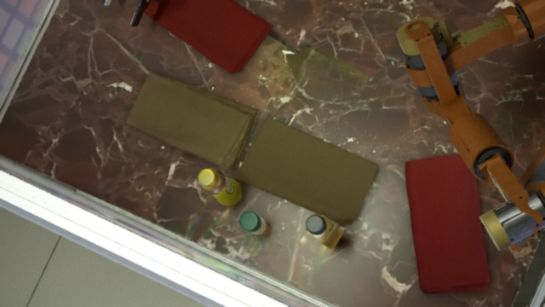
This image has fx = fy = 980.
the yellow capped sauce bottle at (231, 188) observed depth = 1.86 m
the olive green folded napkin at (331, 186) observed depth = 1.90 m
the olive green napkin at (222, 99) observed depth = 1.98 m
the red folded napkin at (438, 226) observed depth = 1.85 m
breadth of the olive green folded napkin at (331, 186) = 0.14 m
